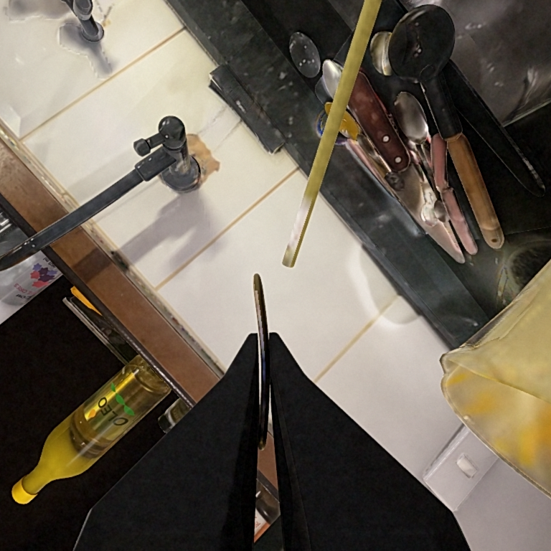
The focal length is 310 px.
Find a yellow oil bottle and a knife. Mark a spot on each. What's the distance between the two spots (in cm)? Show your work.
Yellow oil bottle: at (67, 440), depth: about 40.0 cm
Knife: at (366, 105), depth: about 34.9 cm
Offset across the image: about 55.1 cm
Depth offset = 40.0 - 34.9 = 5.1 cm
Distance = sqrt(offset across the image^2 + depth offset^2) = sqrt(55.1^2 + 5.1^2) = 55.3 cm
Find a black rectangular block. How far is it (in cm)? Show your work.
Pixel: (221, 73)
Edges: (214, 69), (278, 149)
Span in pixels = sqrt((278 - 214)^2 + (149 - 69)^2) = 102 px
Real span: about 13.6 cm
Distance = focal length * real span / span in pixels = 310 * 13.6 / 102 = 41.3 cm
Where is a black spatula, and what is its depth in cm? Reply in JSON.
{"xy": [531, 179], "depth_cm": 28.4}
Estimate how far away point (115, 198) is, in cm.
34.9
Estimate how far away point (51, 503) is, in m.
0.65
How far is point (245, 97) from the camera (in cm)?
42.4
